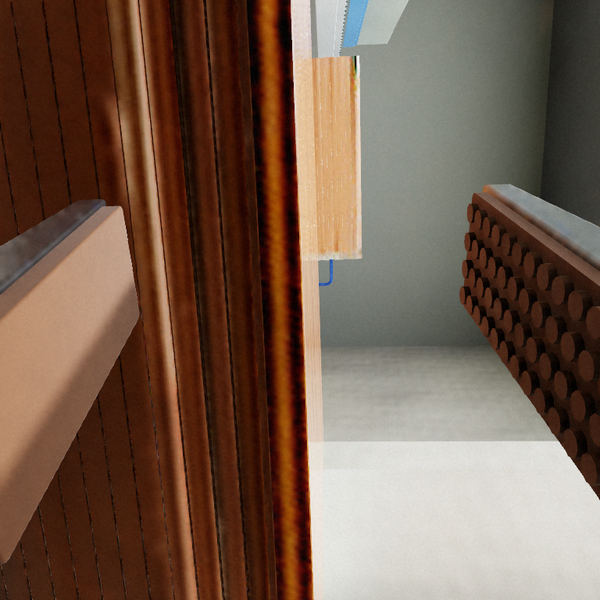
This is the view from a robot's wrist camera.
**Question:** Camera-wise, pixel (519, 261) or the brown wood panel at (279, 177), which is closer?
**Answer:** pixel (519, 261)

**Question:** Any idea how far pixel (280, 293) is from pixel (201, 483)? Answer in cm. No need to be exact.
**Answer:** 11cm

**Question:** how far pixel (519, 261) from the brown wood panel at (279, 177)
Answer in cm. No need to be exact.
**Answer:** 6cm

